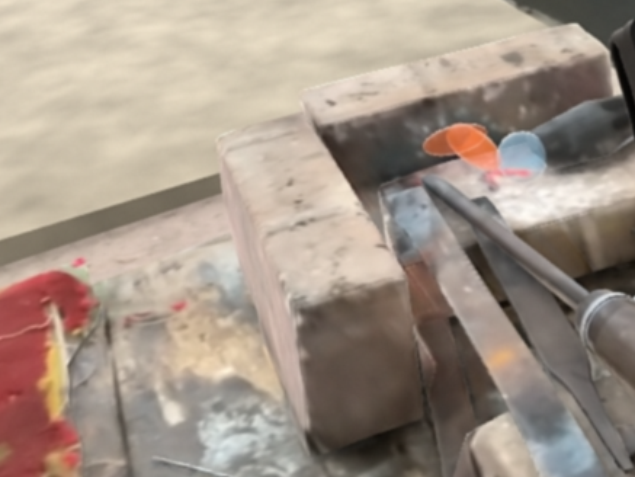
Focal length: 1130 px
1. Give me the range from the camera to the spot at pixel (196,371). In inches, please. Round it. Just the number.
26
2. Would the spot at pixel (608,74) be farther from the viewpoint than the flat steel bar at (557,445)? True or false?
True.
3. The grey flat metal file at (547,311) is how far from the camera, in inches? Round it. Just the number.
22
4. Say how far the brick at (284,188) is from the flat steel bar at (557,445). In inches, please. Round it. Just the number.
9
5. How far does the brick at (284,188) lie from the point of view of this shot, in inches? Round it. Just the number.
25
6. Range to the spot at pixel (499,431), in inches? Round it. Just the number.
20
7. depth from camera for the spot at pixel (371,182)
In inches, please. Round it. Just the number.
28
